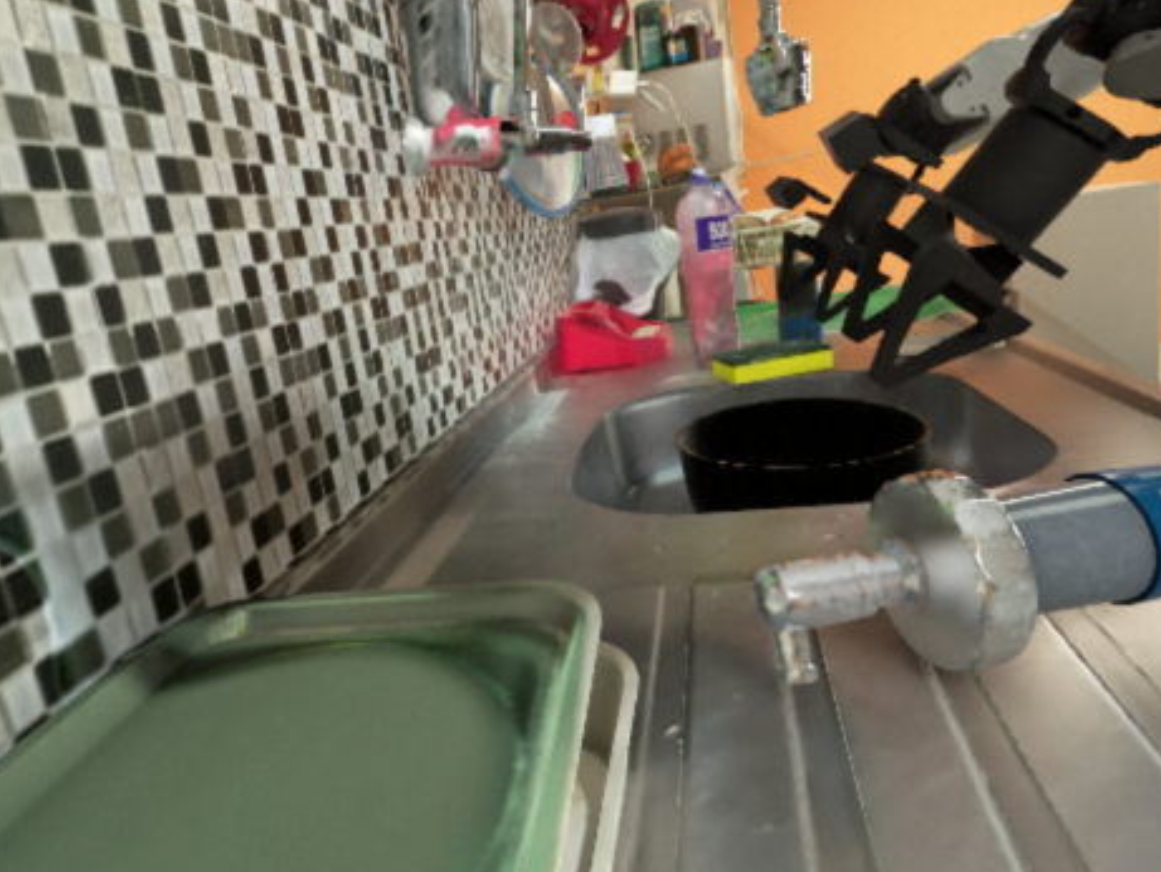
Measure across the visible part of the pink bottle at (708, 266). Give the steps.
Actual size ≈ 18.8 cm
Endpoints: (700, 191), (717, 352)
Size in pixels = √((717 - 700)² + (352 - 191)²) = 162 px
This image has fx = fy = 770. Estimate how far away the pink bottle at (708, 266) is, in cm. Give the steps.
Distance from the camera = focal length × actual size / size in pixels = 770 × 18.8 / 162 = 89.4 cm
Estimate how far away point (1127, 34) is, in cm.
37.5
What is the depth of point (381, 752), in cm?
24.0
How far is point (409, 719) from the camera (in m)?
0.255
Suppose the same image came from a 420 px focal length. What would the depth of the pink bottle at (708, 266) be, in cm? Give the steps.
Distance from the camera = focal length × actual size / size in pixels = 420 × 18.8 / 162 = 48.7 cm
